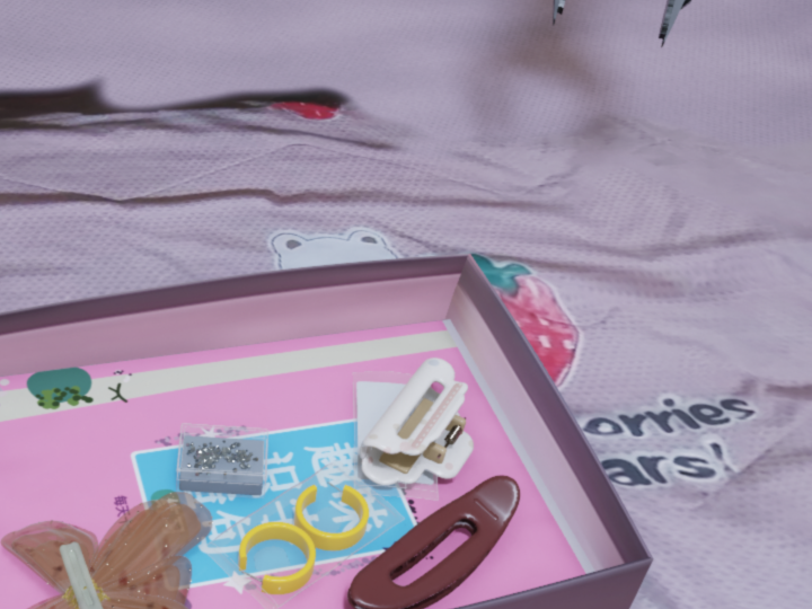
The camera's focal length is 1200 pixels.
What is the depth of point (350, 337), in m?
0.706
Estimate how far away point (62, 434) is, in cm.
63.1
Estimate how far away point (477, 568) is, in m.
0.590
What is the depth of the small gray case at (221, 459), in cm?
60.0
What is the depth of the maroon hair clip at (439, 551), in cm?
59.2
